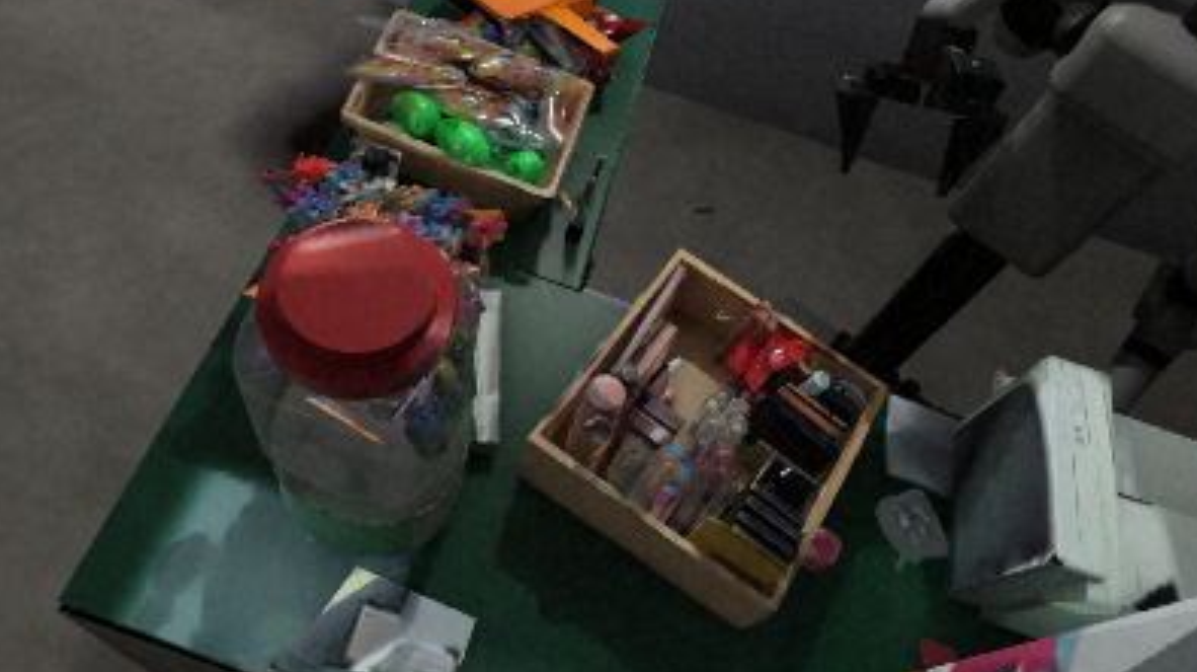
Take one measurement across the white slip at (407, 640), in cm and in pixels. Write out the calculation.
Physical size ≈ 12.9 cm
Edges: (322, 612), (461, 658)
Size in pixels = sqrt((461 - 322)^2 + (658 - 612)^2) = 146 px
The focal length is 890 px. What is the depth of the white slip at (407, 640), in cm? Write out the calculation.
Depth = focal length * physical size / size in pixels = 890 * 12.9 / 146 = 78.6 cm
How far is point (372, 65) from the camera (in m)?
0.97
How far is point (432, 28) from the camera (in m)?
1.00
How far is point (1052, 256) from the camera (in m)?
1.26
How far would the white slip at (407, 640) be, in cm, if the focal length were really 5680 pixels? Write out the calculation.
Depth = focal length * physical size / size in pixels = 5680 * 12.9 / 146 = 501.9 cm
